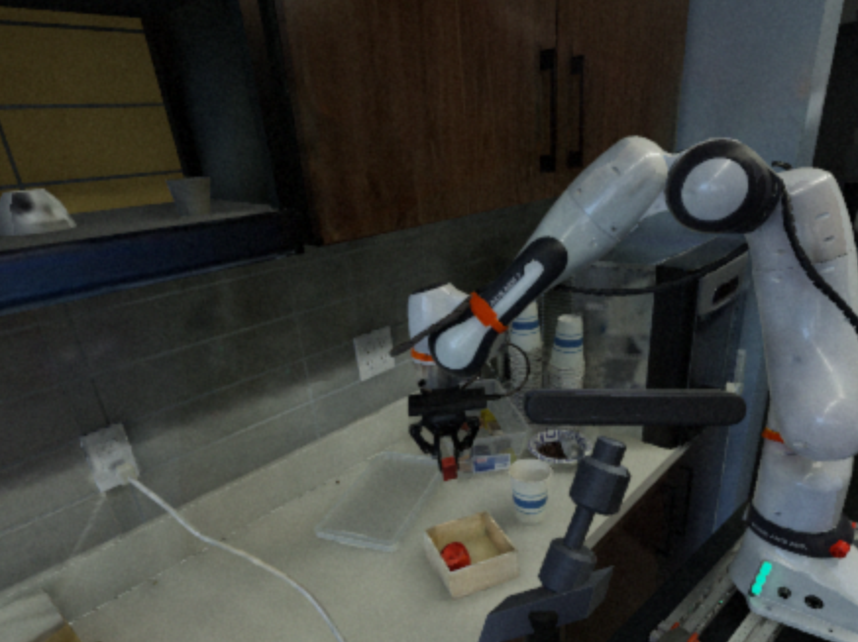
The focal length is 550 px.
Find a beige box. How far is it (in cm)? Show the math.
Location: (483, 570)
Edge pixels: (433, 567), (510, 540)
Apparent size = √((510 − 433)² + (567 − 540)²) = 82 px
True size ≈ 14.7 cm
Distance from the camera = focal length × true size / apparent size = 550 × 14.7 / 82 = 98.6 cm
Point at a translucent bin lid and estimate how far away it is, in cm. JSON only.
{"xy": [366, 525], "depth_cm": 116.1}
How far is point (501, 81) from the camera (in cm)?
97.5
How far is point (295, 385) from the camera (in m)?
1.229
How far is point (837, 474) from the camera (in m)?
0.758
